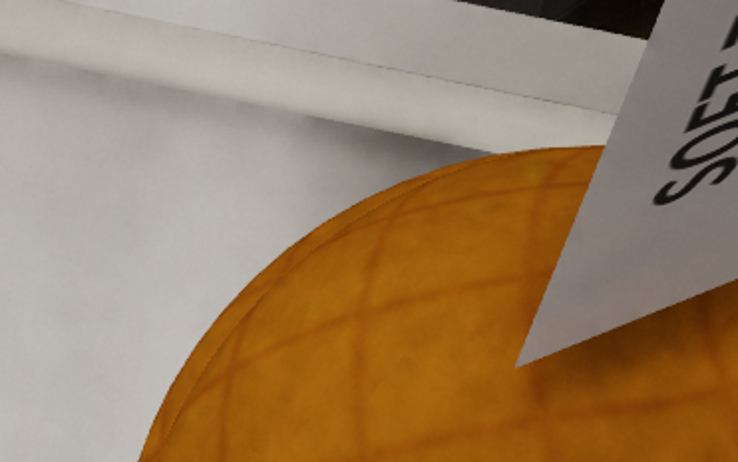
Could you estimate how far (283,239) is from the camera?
1.094ft

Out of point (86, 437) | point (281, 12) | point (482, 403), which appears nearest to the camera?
point (482, 403)

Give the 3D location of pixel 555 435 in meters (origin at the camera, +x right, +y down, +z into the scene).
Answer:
(0.015, 0.016, 0.120)

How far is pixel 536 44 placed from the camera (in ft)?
0.804

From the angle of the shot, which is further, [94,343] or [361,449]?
[94,343]

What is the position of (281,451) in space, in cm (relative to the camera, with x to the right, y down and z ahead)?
(-0.8, 1.9, 12.9)

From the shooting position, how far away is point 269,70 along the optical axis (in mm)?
273

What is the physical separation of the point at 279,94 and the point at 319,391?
18.2 cm

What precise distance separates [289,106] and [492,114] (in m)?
0.064

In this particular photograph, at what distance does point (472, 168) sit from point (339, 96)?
5.73 inches

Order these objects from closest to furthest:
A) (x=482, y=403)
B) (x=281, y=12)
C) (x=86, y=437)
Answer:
(x=482, y=403) → (x=281, y=12) → (x=86, y=437)

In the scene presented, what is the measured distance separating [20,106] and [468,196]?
0.210m

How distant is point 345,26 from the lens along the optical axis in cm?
24.2

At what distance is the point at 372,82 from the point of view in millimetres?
262

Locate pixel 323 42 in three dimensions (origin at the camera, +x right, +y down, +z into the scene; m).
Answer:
(-0.007, -0.031, 0.242)

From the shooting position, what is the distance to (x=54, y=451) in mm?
329

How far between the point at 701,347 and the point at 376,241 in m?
0.031

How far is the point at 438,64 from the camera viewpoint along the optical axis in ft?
0.799

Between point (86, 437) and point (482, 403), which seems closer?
point (482, 403)

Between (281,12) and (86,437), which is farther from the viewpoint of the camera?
(86,437)

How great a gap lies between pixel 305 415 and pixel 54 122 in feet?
0.705

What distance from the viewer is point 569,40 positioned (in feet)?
0.805

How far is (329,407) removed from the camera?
0.419 feet
